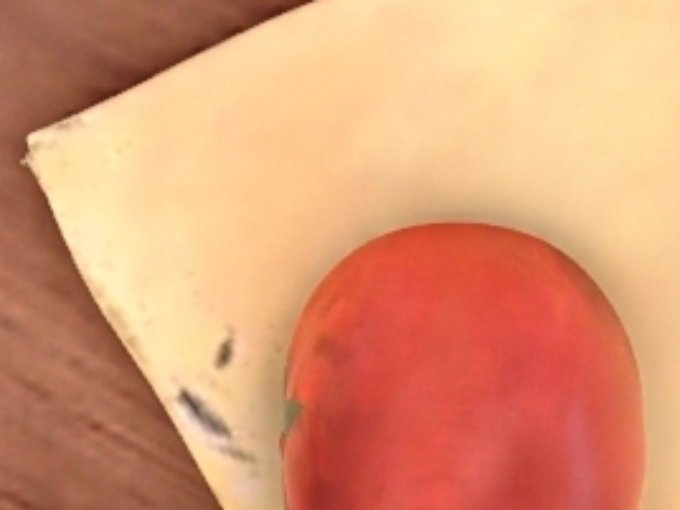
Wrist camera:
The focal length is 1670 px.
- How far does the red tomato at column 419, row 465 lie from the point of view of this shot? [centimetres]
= 18.1
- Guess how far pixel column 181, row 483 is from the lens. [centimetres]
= 22.1
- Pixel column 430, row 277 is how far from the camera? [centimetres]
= 18.8
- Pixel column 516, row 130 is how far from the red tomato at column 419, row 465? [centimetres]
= 4.2
